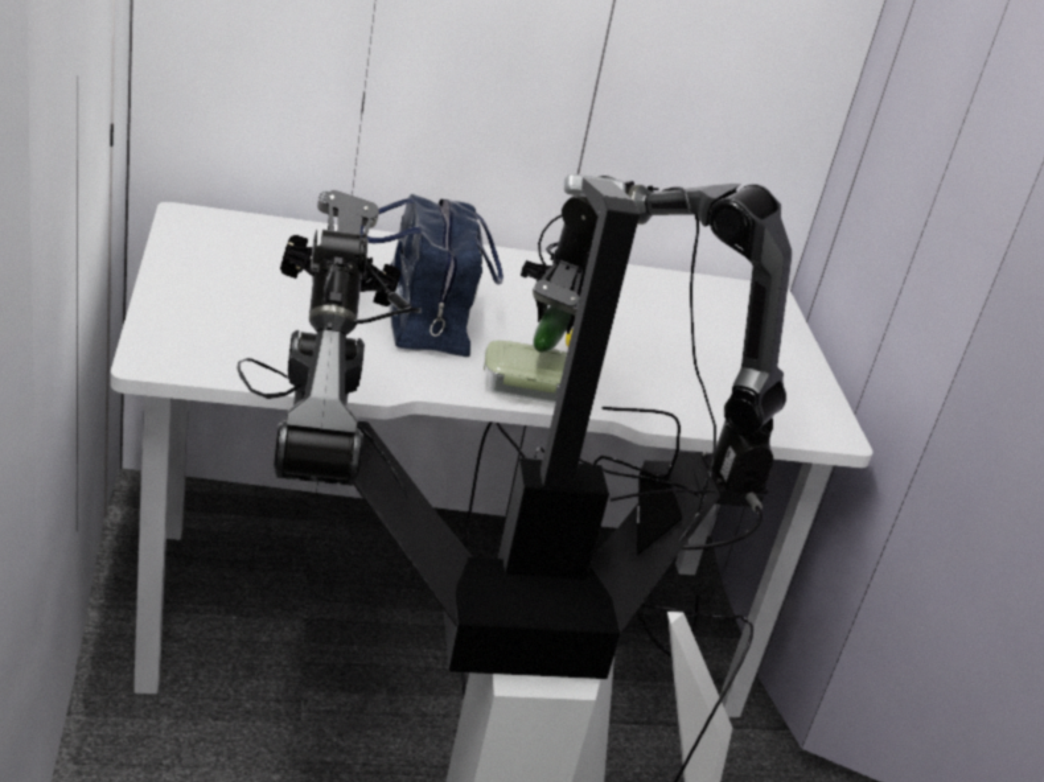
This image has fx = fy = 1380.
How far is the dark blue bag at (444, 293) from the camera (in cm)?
232.8
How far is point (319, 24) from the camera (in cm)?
237.5
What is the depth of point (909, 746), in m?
2.543
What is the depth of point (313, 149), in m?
2.504
